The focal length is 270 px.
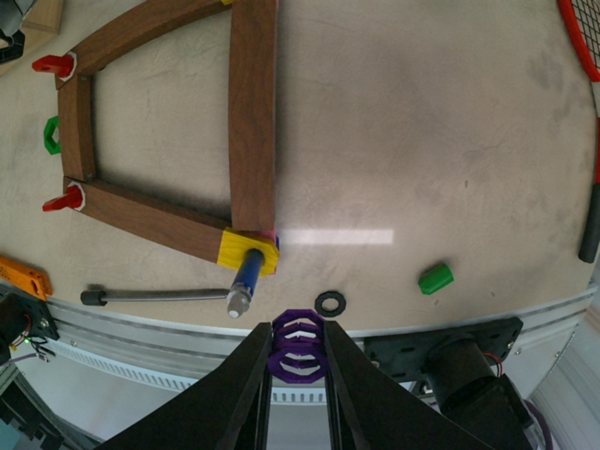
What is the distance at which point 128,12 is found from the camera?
4.42 inches

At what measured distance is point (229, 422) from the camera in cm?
3.7

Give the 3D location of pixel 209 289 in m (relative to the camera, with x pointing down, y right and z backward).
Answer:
(0.054, -0.076, -0.210)

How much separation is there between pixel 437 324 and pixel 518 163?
0.167 meters

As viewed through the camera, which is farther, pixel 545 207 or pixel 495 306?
pixel 495 306

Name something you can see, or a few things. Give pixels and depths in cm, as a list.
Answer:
- rod (95,295): 20.4 cm
- bolt (240,302): 12.2 cm
- dark brown wooden structure (74,115): 13.6 cm
- racket (587,239): 17.4 cm

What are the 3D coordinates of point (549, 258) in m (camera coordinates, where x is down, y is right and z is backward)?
(0.036, 0.273, -0.198)

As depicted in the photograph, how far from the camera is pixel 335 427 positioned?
0.064 metres

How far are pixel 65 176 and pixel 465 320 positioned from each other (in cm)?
38.9

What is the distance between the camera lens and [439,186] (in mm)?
177

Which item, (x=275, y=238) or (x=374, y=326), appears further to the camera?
(x=374, y=326)

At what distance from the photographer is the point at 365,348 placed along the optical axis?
0.735 feet

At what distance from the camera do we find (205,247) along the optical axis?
0.557 feet

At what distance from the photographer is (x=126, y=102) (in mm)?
157

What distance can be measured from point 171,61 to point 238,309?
0.170 m

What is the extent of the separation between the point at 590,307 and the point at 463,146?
15.84 inches

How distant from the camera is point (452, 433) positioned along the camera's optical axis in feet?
0.094

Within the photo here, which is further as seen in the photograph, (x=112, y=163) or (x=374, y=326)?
(x=374, y=326)
